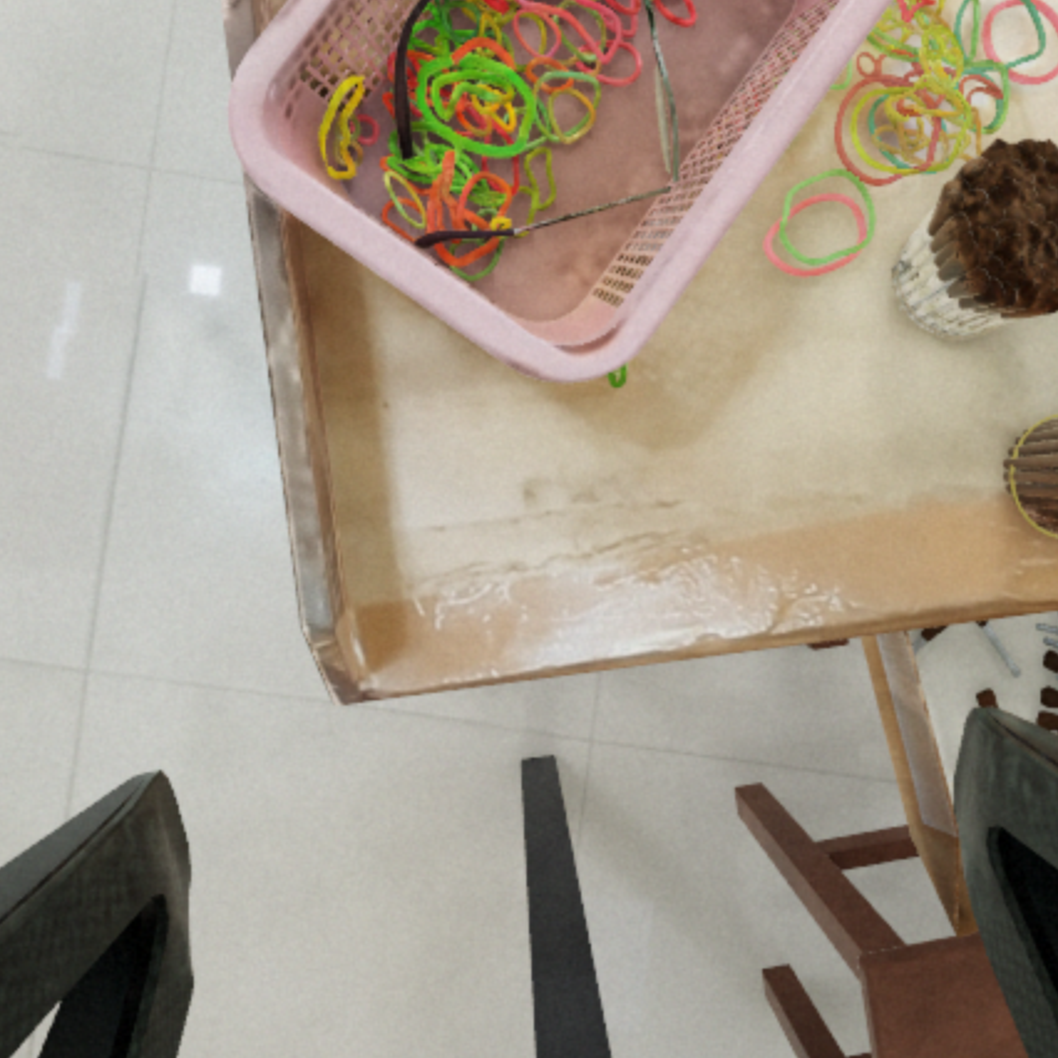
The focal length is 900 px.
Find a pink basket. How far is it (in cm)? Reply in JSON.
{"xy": [535, 294], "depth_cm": 36.3}
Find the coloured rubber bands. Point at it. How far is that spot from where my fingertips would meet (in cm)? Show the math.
Where the fingertips would meet: pixel (573, 794), depth ≈ 9.7 cm
Coloured rubber bands: pixel (930, 60), depth ≈ 37.1 cm
Forward = object depth − fingertip depth = 37.1 − 9.7 = 27.4 cm
Right of the fingertips ≈ 14.7 cm
Down from the fingertips ≈ -20.6 cm
Distance = √(forward² + right² + down²) = √(27.4² + 14.7² + (-20.6)²) = 37.3 cm
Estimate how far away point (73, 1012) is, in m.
0.08
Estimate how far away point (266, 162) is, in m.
0.30
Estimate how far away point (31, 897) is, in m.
0.07
